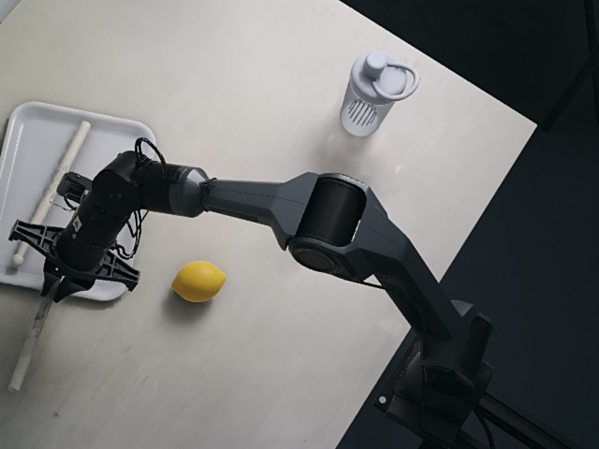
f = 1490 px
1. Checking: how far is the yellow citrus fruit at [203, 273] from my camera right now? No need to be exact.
About 6 ft from the camera.
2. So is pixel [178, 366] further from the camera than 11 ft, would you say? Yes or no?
No
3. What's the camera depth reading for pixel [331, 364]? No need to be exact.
6 ft from the camera.
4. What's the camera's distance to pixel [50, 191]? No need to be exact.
About 6 ft.
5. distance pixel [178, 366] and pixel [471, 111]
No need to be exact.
Estimated: 2 ft.
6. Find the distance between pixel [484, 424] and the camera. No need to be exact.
It's about 6 ft away.
